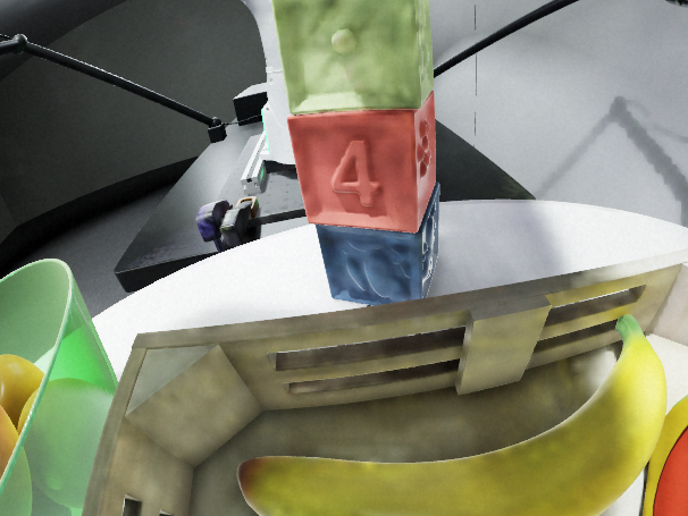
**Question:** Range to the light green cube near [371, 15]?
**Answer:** 95 millimetres

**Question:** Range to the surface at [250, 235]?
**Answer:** 413 millimetres

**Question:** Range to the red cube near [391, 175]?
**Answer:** 131 millimetres

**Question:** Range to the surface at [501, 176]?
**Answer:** 463 millimetres

